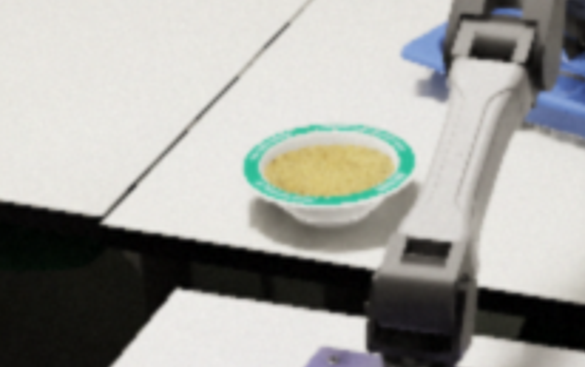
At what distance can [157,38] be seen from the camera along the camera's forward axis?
4005 millimetres

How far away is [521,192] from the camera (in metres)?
3.676

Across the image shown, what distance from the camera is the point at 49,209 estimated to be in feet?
12.123

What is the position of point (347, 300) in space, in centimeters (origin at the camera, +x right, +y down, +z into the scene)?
(5.7, 12.0, 405.5)

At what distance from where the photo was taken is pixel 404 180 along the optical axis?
3.609 metres

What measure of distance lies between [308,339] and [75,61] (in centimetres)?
65.1

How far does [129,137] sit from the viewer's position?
12.508 ft

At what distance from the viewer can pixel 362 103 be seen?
3853 millimetres

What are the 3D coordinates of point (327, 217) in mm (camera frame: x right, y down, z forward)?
(33, 31, 3612)

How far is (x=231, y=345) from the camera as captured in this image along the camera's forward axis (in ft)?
11.207

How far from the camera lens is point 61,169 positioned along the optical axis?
148.11 inches
